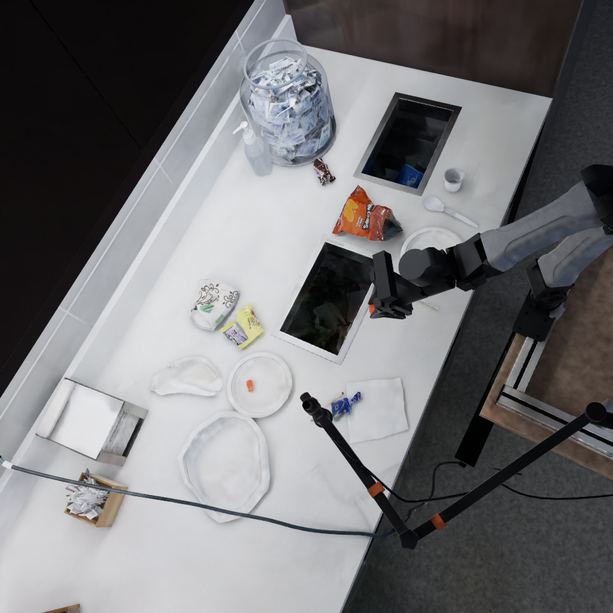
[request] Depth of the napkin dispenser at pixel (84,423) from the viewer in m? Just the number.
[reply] 1.16
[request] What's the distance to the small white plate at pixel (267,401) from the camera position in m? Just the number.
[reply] 1.21
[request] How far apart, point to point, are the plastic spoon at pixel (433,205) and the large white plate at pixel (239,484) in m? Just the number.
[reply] 0.79
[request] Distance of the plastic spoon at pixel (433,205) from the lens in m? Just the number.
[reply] 1.31
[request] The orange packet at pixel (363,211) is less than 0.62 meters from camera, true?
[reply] No.
